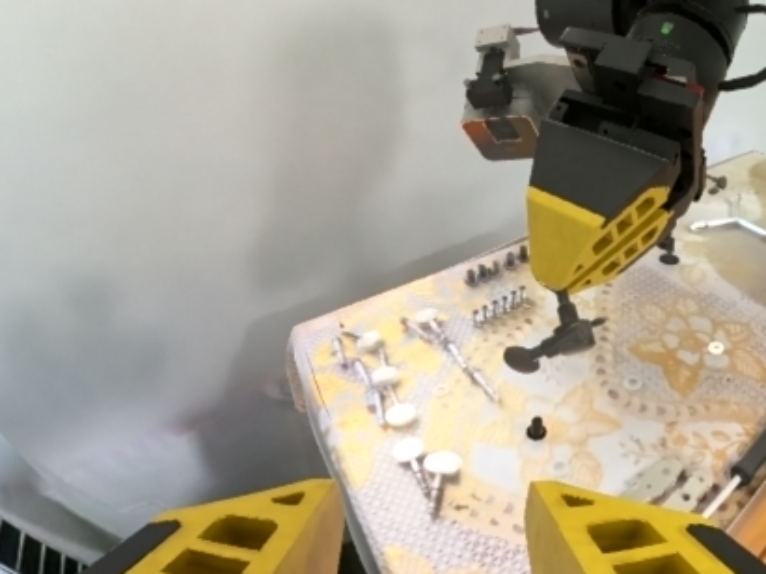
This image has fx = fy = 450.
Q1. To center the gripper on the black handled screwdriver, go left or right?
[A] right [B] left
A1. [A]

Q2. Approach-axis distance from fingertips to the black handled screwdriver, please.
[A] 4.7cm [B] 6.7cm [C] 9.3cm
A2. [C]

